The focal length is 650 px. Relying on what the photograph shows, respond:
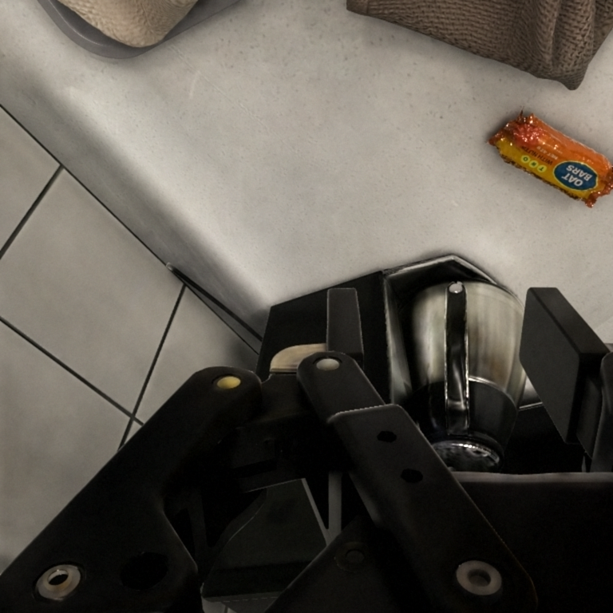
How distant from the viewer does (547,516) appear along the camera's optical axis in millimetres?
89

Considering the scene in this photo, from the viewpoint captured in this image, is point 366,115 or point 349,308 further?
point 366,115

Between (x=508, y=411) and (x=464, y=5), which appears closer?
(x=464, y=5)

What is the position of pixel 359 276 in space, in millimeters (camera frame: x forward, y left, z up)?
(768, -63, 35)

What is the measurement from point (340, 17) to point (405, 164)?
0.515 feet

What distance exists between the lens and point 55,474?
0.59 metres

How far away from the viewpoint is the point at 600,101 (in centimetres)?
57.0

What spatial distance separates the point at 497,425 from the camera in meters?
0.64

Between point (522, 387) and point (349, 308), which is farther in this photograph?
point (522, 387)

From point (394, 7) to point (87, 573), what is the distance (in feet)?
1.66

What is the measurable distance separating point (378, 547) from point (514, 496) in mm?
22

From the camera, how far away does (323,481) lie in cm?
12.6

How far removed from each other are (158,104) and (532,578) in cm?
63.1

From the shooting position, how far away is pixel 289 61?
587 mm

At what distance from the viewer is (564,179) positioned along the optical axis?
23.68 inches

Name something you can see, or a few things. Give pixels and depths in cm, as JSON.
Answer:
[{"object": "snack packet", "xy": [583, 166], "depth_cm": 58.9}]

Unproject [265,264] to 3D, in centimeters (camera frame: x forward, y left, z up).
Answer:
(77.8, 4.9, 5.0)

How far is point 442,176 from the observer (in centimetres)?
65.1
